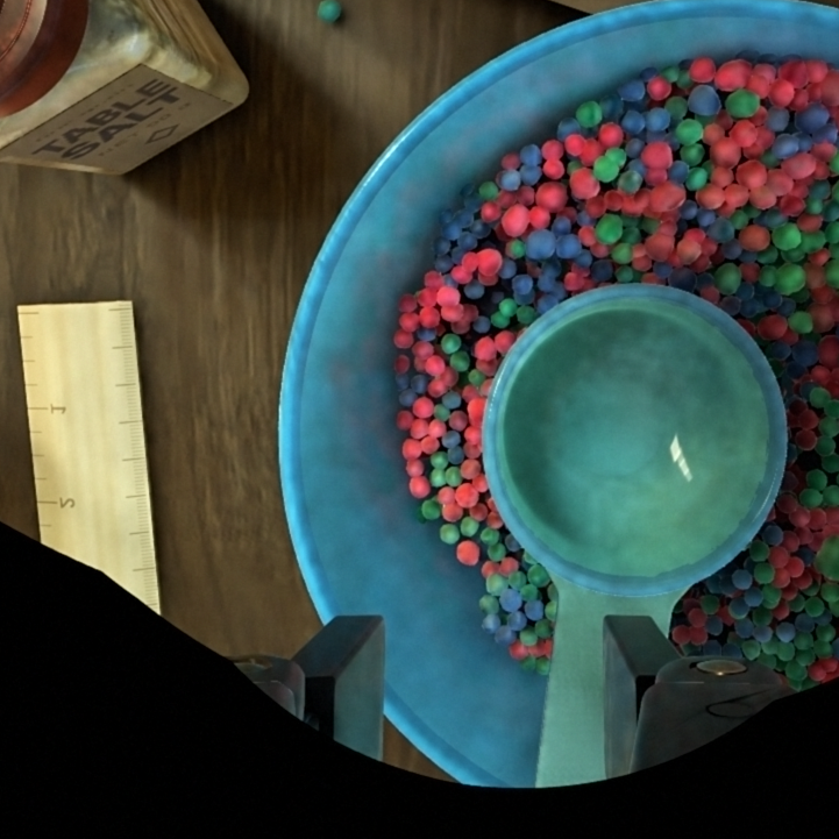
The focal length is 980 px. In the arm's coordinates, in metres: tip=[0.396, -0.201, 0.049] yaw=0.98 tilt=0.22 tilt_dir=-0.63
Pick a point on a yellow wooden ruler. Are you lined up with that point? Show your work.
Yellow wooden ruler: pixel (90, 372)
Spot straight below the gripper: (505, 494)
Error right in the picture ≈ -0.110 m
Error up in the picture ≈ 0.024 m
Picture right, in the arm's axes = (cos(yaw), sin(yaw)) = (cos(0.98), sin(0.98)) = (0.557, 0.830)
Picture up, in the arm's axes = (-sin(yaw), cos(yaw)) = (-0.830, 0.557)
Move = error right * picture right + error up * picture up = -0.110 * (0.557, 0.830) + 0.024 * (-0.830, 0.557) = (-0.081, -0.078) m
Target = tip + move = (0.396, -0.201) + (-0.081, -0.078) = (0.315, -0.279) m
Length of the move = sqrt((-0.081)^2 + (-0.078)^2) = 0.112 m
Lined up (within 0.02 m)? 0.112 >= 0.02, so no
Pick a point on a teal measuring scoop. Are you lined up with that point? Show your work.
Teal measuring scoop: pixel (617, 413)
Spot straight below the gripper: (505, 494)
Error right in the picture ≈ 0.025 m
Error up in the picture ≈ 0.019 m
Picture right, in the arm's axes = (cos(yaw), sin(yaw)) = (cos(0.98), sin(0.98)) = (0.557, 0.830)
Picture up, in the arm's axes = (-sin(yaw), cos(yaw)) = (-0.830, 0.557)
Move = error right * picture right + error up * picture up = 0.025 * (0.557, 0.830) + 0.019 * (-0.830, 0.557) = (-0.002, 0.031) m
Target = tip + move = (0.396, -0.201) + (-0.002, 0.031) = (0.394, -0.170) m
Length of the move = sqrt((-0.002)^2 + 0.031^2) = 0.031 m
Lined up (within 0.02 m)? 0.031 >= 0.02, so no
